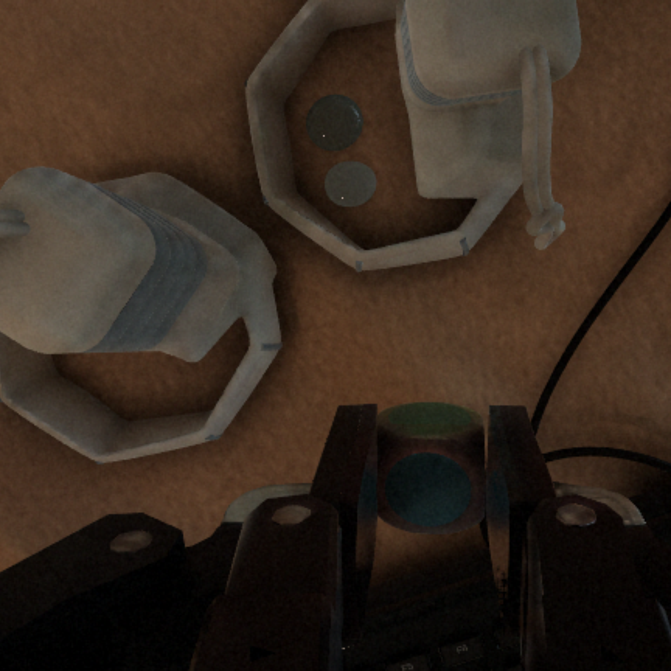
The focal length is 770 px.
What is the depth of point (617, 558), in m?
0.087
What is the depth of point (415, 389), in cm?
27.3
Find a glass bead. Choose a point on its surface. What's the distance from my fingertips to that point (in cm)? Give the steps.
Where the fingertips would meet: at (430, 456), depth ≈ 14.1 cm
Glass bead: at (331, 125), depth ≈ 26.6 cm
Ahead = object depth - fingertip depth = 26.6 - 14.1 = 12.5 cm
Right of the fingertips ≈ -3.3 cm
Down from the fingertips ≈ -9.5 cm
Distance = sqrt(ahead^2 + right^2 + down^2) = sqrt(12.5^2 + (-3.3)^2 + (-9.5)^2) = 16.0 cm
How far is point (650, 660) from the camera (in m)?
0.065
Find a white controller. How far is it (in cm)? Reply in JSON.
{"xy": [454, 73], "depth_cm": 15.6}
